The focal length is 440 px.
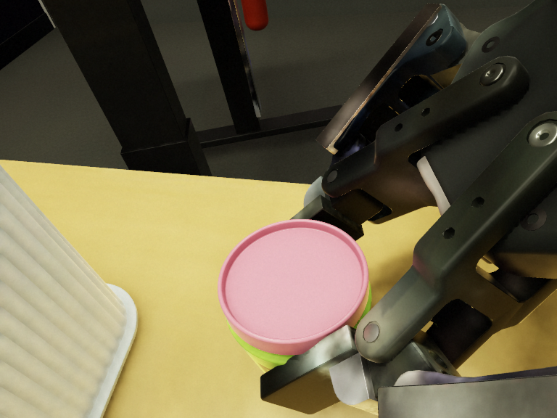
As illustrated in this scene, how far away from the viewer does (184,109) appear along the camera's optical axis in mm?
1791

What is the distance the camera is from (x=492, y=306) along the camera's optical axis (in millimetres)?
103

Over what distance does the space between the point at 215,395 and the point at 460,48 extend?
0.155 meters

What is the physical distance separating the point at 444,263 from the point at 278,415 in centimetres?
10.7

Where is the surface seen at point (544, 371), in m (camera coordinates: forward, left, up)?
(0.074, -0.044, -0.027)

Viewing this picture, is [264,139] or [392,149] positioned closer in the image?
[392,149]

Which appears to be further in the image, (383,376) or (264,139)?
(264,139)

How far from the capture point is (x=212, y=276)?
8.69 inches

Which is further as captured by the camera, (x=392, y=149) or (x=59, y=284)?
(x=59, y=284)

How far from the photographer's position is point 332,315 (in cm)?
12.6

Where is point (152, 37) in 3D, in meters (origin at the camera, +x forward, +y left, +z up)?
(0.452, 0.128, 0.175)

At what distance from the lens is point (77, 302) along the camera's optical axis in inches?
6.84

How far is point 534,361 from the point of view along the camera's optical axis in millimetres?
166

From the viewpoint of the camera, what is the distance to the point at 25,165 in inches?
12.66

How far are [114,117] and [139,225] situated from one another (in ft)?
0.872

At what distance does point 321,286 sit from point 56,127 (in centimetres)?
202.2

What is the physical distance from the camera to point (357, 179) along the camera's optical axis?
5.47 inches

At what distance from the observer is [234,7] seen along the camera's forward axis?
31.6cm

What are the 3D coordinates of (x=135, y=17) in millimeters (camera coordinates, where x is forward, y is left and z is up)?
(409, 132, 176)

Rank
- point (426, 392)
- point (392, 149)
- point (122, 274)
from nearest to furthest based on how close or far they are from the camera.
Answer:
point (426, 392), point (392, 149), point (122, 274)

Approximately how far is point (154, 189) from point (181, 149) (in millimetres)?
242

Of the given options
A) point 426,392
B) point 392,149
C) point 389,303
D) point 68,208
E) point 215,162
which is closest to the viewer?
point 426,392

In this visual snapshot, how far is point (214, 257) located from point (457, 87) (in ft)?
0.494
